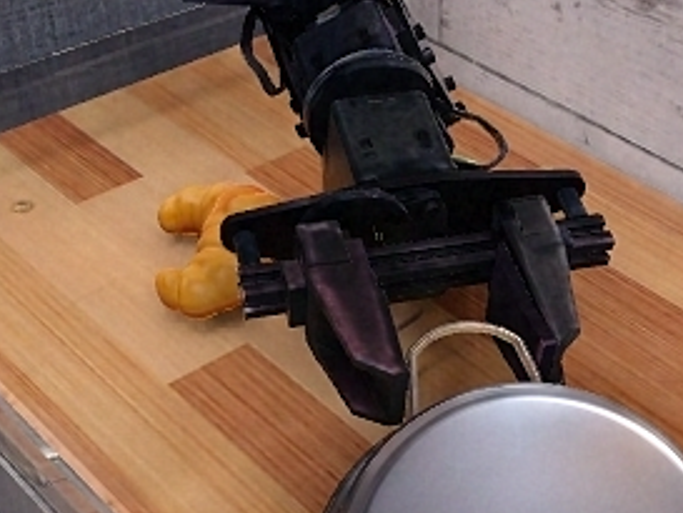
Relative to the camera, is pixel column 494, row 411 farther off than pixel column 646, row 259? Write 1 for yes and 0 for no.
0
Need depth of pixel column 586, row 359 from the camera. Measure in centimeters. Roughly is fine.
39 cm
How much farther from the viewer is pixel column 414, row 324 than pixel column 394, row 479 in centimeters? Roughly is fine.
15 cm
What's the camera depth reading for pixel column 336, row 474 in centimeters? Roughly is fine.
35 cm
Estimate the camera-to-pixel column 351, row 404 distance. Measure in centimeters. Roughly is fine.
30 cm
